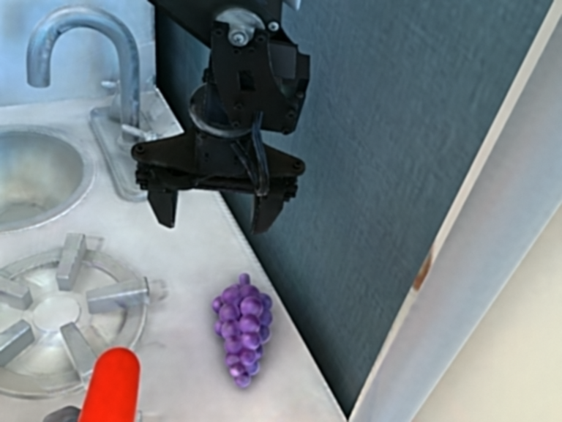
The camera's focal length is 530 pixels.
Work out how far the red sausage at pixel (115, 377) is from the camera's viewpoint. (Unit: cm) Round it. 25 centimetres
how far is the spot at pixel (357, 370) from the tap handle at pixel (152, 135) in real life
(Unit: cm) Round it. 28 centimetres
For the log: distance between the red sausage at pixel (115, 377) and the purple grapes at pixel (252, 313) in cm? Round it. 16 centimetres
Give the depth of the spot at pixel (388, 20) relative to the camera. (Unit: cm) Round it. 29 centimetres
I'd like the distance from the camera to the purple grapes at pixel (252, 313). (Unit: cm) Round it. 39 centimetres
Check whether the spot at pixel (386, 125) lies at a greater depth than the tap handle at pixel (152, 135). No
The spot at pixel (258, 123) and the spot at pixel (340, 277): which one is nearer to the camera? The spot at pixel (258, 123)
